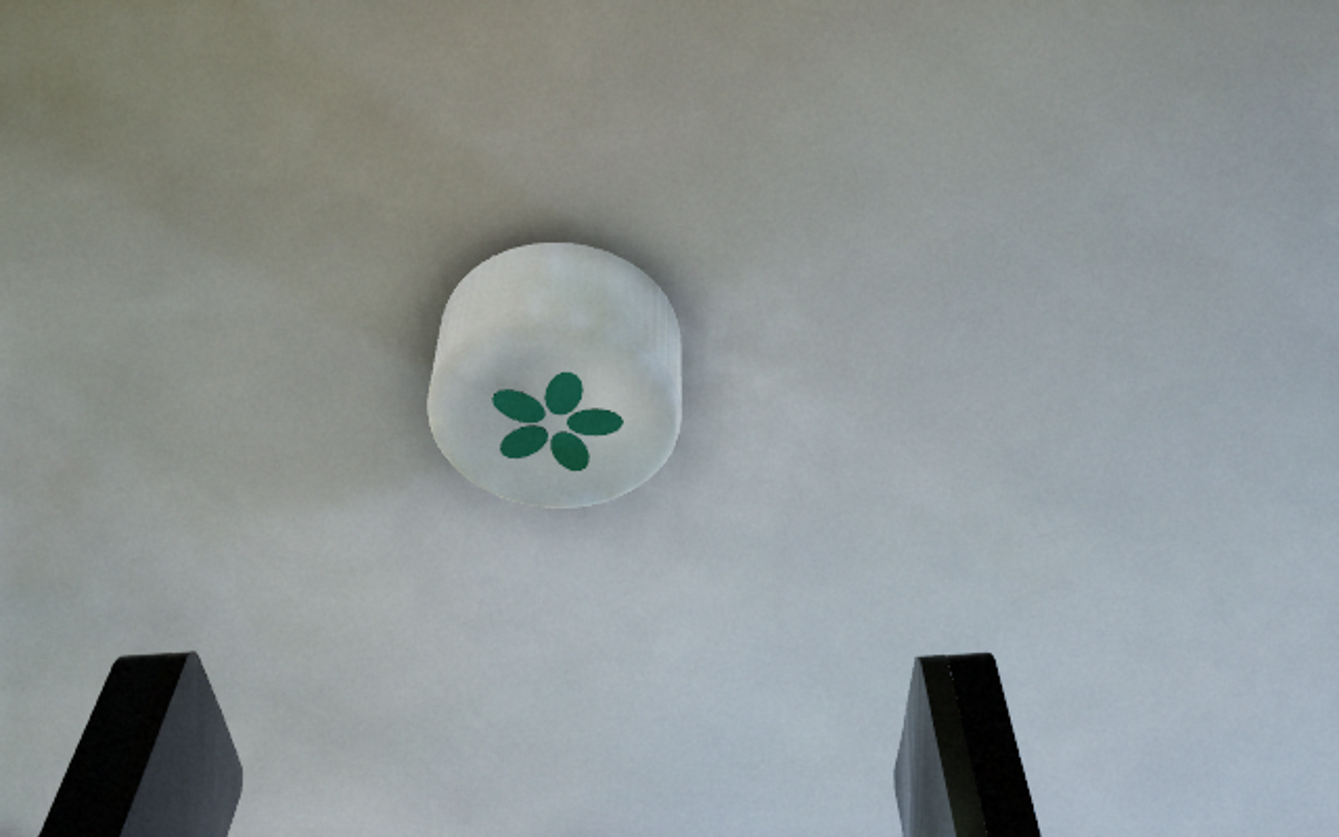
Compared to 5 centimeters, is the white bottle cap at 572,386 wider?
No
